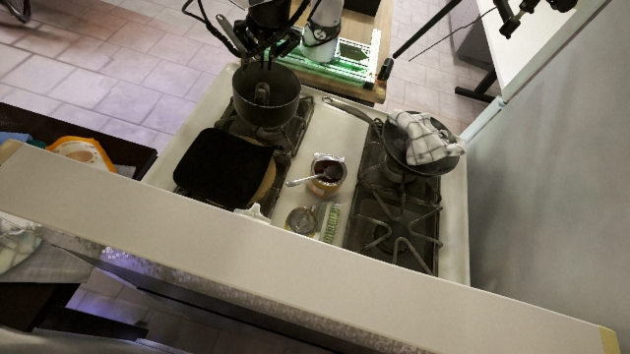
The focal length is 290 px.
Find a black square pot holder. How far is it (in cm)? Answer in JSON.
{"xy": [207, 160], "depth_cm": 61.7}
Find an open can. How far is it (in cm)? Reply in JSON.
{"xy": [325, 160], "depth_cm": 69.3}
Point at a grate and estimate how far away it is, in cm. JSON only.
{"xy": [402, 208], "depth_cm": 66.6}
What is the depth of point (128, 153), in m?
0.84
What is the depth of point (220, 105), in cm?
78.5
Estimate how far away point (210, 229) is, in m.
0.33
